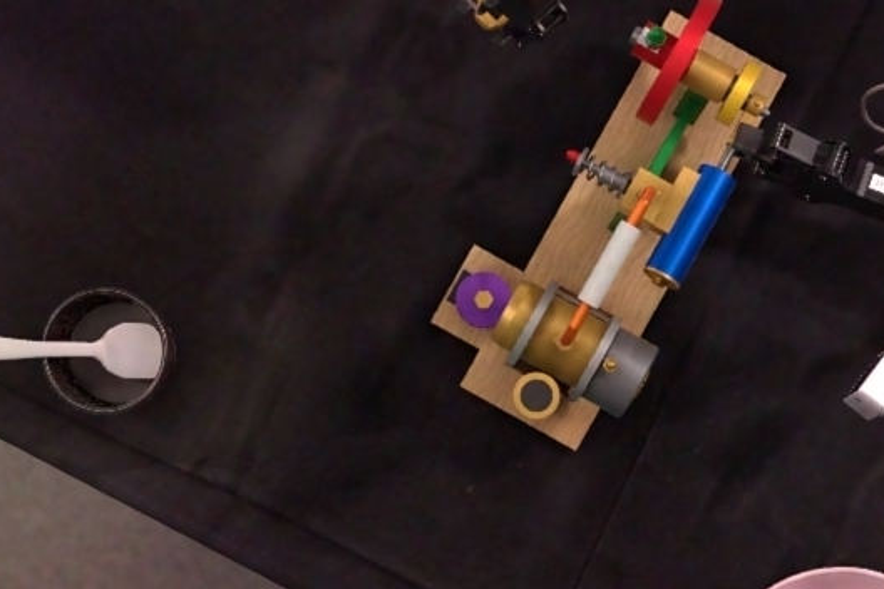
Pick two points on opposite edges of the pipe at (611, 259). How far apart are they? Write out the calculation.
Real span ≈ 13.0 cm
Opposite edges: (560, 351), (654, 184)
Span in the image = √((654 − 560)² + (351 − 184)²) = 192 px
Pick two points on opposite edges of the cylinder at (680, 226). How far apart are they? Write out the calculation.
Real span ≈ 9.1 cm
Opposite edges: (651, 280), (714, 165)
Span in the image = √((714 − 651)² + (280 − 165)²) = 131 px
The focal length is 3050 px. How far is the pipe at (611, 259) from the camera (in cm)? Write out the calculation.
Depth = focal length × real span / span in the image = 3050 × 13.0 / 192 = 206.5 cm
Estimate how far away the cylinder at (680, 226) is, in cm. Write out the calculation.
Depth = focal length × real span / span in the image = 3050 × 9.1 / 131 = 211.9 cm
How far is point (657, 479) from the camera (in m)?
2.214
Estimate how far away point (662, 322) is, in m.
2.216
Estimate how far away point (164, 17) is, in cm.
220.5
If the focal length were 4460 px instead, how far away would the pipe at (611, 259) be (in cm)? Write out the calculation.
Depth = focal length × real span / span in the image = 4460 × 13.0 / 192 = 302.0 cm
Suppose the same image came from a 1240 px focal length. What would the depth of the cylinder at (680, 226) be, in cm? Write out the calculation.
Depth = focal length × real span / span in the image = 1240 × 9.1 / 131 = 86.1 cm
